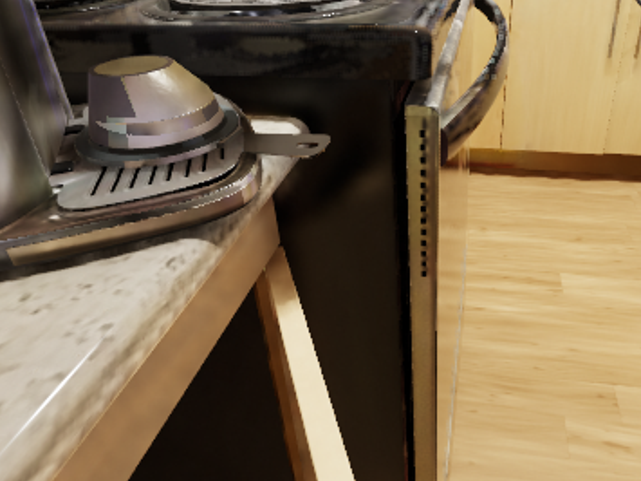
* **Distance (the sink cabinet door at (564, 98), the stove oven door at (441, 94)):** 1596 millimetres
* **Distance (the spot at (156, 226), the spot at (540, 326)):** 1278 millimetres
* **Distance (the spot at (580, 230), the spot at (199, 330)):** 1616 millimetres
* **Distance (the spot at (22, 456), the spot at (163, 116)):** 160 millimetres
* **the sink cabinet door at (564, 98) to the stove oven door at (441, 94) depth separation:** 1332 millimetres
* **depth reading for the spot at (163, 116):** 277 millimetres
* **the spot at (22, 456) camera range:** 178 millimetres
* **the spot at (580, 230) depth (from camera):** 1641 millimetres
